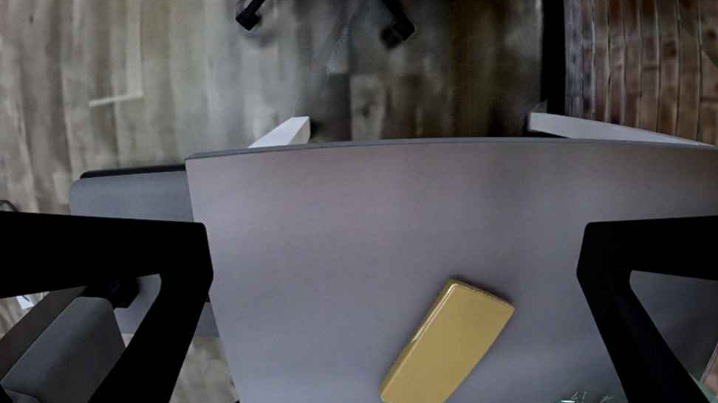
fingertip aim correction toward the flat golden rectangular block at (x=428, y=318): right by 4.1 cm, down by 16.4 cm
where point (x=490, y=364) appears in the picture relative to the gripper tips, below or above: below
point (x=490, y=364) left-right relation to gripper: right
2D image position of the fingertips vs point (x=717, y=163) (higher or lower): lower
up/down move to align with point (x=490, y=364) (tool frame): down by 24.7 cm
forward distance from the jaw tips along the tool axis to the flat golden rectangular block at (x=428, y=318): 21.2 cm
